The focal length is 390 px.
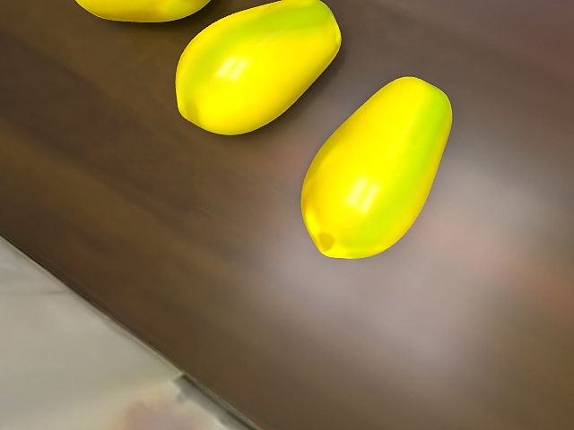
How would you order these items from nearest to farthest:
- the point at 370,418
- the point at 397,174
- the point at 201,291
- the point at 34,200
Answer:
the point at 397,174
the point at 370,418
the point at 201,291
the point at 34,200

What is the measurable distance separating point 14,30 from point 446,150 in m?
0.36

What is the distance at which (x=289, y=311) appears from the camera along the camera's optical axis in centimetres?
27.6

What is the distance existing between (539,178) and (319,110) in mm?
144

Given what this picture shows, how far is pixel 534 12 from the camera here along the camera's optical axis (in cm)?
24.2

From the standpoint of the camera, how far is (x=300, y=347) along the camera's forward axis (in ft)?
0.90

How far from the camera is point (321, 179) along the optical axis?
8.26 inches

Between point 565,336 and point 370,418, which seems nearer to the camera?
point 565,336

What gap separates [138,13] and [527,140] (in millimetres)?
265

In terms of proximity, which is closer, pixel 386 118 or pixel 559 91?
pixel 386 118

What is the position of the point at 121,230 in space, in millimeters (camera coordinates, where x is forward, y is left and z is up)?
(306, 128, -12)

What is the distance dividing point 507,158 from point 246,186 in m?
0.17

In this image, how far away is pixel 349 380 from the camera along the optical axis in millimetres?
267

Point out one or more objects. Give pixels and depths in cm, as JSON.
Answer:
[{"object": "yellow green papaya", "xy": [245, 58], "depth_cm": 21.8}]

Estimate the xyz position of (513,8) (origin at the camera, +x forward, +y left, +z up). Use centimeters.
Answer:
(24.5, -14.1, 12.8)

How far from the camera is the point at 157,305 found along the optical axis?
299mm

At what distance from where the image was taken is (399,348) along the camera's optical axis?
0.852 ft

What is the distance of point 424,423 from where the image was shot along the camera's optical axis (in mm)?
256
